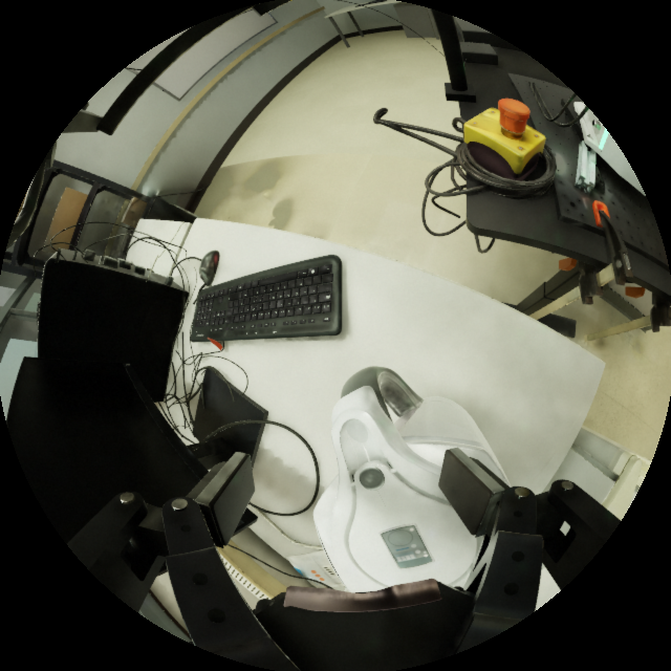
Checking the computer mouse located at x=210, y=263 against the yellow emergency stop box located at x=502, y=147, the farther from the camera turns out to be the computer mouse.
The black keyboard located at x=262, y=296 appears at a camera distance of 474 mm.
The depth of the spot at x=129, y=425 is 282 mm.
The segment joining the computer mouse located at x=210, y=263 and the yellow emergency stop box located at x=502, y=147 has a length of 689 mm.
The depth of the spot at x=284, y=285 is 450 mm.
